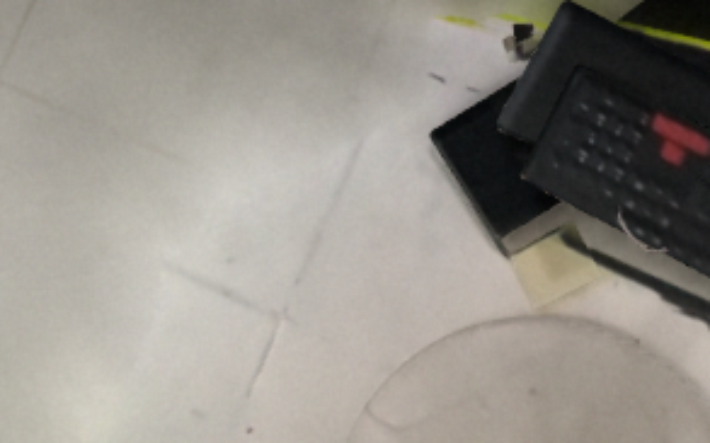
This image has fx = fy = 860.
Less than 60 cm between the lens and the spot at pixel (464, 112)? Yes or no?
No

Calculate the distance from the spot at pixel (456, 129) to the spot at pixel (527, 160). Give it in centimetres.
8.4

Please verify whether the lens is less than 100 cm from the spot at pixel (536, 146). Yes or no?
Yes

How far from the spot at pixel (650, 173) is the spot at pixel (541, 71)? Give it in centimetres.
14.2

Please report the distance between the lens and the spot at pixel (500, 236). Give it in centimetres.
85.1

